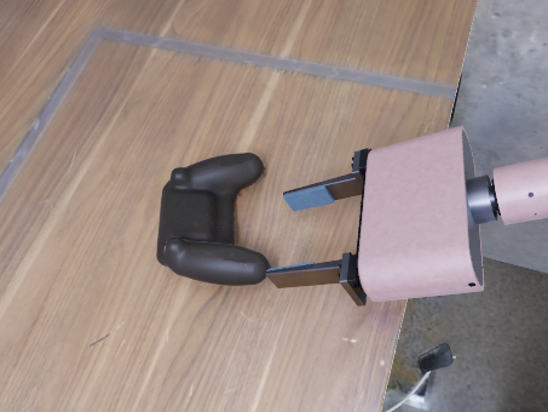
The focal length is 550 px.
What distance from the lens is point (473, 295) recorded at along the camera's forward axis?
1388 millimetres

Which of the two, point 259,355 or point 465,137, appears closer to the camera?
point 465,137

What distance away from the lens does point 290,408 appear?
49.7 centimetres

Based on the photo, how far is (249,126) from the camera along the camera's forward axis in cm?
65.7

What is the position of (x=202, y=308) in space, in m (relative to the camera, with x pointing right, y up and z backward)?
(-0.071, -0.102, -0.556)

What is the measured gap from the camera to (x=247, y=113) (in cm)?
66.7

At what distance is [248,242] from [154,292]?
10.8 centimetres

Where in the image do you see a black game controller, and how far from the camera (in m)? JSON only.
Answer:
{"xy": [211, 235], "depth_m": 0.545}

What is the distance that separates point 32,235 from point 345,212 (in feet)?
1.129

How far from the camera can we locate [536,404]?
1.244 metres

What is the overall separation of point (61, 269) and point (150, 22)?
1.187ft

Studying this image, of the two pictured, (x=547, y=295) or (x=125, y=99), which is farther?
(x=547, y=295)

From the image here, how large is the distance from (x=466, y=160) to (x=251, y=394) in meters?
0.284

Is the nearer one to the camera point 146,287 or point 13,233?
point 146,287

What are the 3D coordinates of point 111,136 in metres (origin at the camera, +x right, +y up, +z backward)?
(-0.194, 0.084, -0.678)

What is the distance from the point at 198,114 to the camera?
676 mm

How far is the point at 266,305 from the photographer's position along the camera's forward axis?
1.794 feet

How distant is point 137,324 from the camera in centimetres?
55.8
